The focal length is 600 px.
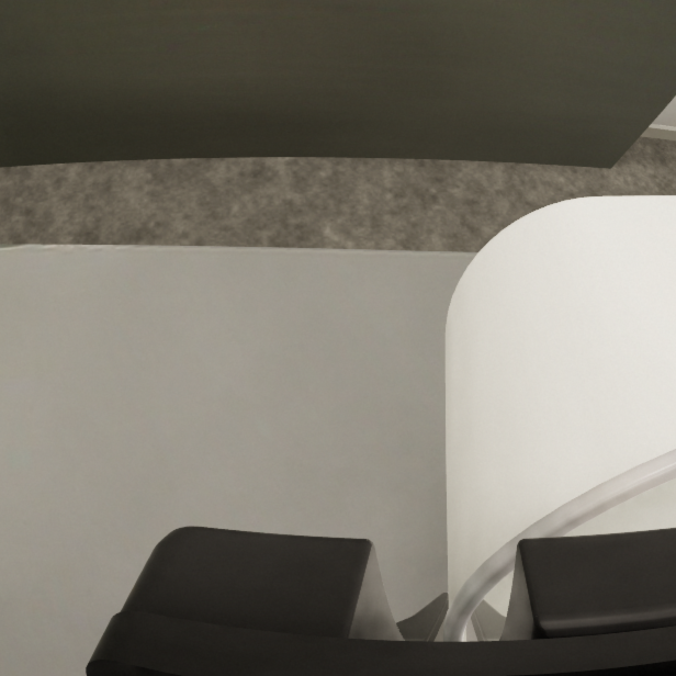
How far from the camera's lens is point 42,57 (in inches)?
38.94

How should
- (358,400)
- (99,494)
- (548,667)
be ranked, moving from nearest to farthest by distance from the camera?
(548,667), (99,494), (358,400)

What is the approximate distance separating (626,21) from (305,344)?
3.437ft

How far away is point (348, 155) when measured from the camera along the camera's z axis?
4.652 feet

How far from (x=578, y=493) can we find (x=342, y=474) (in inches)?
13.82

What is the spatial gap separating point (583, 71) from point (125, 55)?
970 mm

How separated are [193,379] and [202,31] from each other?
2.738 feet

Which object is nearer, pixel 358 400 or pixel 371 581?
pixel 371 581

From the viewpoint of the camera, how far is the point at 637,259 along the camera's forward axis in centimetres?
10.1

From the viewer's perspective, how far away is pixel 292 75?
1.134 meters

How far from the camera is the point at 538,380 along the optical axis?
9.0cm

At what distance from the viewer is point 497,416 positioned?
9.3cm

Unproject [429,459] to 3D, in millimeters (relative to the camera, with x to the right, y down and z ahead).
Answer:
(64, 87, 422)

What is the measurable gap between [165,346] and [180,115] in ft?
3.118

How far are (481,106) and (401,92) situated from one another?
0.662 feet

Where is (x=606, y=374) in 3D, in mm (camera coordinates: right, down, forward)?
(38, 6, 80)

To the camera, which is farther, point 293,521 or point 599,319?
point 293,521

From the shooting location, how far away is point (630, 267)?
0.326ft

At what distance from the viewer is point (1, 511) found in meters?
0.366

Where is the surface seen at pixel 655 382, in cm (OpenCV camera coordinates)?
(4.3, 0.7, 7.4)

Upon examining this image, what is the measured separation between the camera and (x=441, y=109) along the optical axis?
1.273 meters

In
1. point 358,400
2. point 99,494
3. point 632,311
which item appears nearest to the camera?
point 632,311
